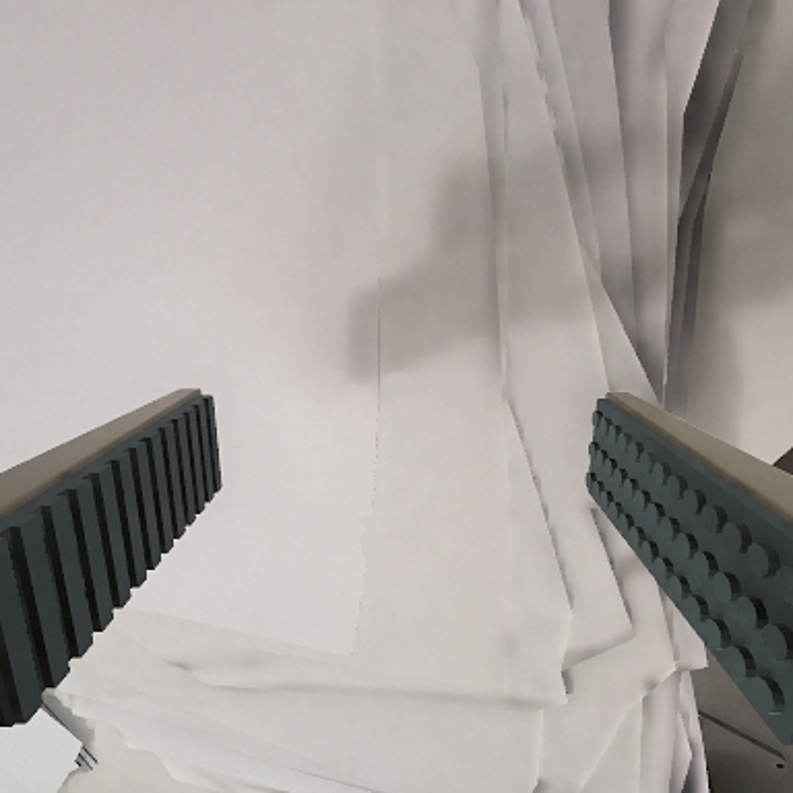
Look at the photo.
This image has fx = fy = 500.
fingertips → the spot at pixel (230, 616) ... 4.2 in
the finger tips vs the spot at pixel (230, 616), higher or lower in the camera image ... higher
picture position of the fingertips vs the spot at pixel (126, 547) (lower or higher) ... higher
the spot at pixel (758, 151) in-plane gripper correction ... 4.1 in to the right, then 2.5 in up
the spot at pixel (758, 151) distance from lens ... 5.8 in
